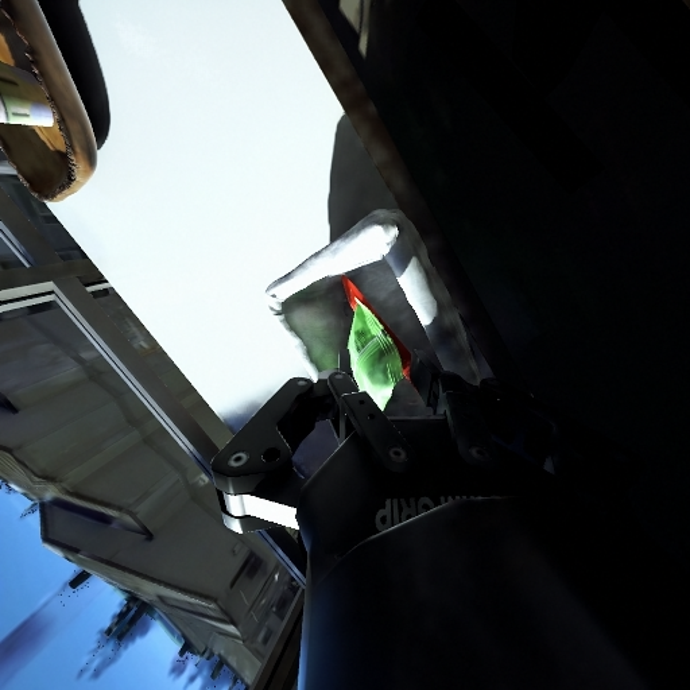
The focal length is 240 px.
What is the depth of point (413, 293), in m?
0.156
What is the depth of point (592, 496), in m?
0.075
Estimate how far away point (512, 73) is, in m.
0.616
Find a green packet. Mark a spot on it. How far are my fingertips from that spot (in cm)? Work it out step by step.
Where the fingertips would meet: pixel (379, 361), depth ~ 17.3 cm
Green packet: pixel (371, 363), depth ~ 19.7 cm
Ahead = object depth - fingertip depth = 19.7 - 17.3 = 2.4 cm
Right of the fingertips ~ -0.3 cm
Down from the fingertips ~ 0.3 cm
Distance = sqrt(ahead**2 + right**2 + down**2) = sqrt(2.4**2 + (-0.3)**2 + 0.3**2) = 2.4 cm
